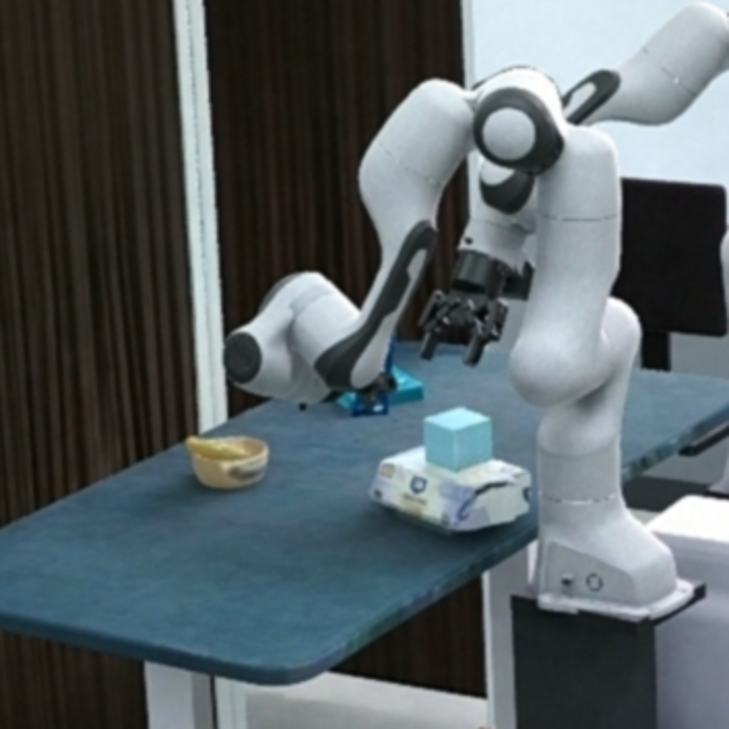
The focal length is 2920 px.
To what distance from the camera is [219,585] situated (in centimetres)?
408.3

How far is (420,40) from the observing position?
5.083 metres

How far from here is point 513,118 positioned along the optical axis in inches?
144.97

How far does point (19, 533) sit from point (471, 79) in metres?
1.244

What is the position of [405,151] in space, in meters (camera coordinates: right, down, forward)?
(0.053, -0.274, 3.772)

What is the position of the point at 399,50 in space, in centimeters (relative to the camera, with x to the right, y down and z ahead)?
(6.1, -54.9, 511.1)

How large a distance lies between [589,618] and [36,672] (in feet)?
4.241

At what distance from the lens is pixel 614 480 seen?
389.2 centimetres

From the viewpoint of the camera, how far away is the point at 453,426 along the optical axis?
4.239m

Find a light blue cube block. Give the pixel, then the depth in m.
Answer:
(457, 449), 4.234 m

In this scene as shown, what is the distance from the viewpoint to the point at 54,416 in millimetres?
4761

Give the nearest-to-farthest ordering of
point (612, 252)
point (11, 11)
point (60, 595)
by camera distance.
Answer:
point (612, 252) < point (60, 595) < point (11, 11)

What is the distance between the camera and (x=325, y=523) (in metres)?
4.311

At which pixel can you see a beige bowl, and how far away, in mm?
[207, 467], 4470 mm

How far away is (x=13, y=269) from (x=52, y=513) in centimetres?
45.5

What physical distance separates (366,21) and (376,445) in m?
0.869

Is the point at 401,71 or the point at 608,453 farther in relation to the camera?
the point at 401,71

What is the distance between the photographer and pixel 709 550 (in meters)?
4.060

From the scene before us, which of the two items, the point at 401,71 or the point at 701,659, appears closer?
the point at 701,659
